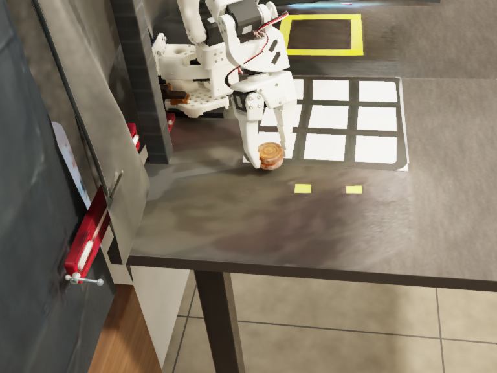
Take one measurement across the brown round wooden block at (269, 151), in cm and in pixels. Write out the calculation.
True size ≈ 3.4 cm
Edge pixels: (268, 142), (273, 169)
Size in pixels = √((273 - 268)² + (169 - 142)²) = 27 px
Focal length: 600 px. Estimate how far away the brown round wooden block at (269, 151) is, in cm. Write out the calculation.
Distance = focal length · true size / size in pixels = 600 · 3.4 / 27 = 75.6 cm
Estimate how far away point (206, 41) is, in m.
0.751
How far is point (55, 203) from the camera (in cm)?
55.5
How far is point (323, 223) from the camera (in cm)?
65.9
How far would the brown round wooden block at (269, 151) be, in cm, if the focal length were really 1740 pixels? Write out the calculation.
Distance = focal length · true size / size in pixels = 1740 · 3.4 / 27 = 219.1 cm
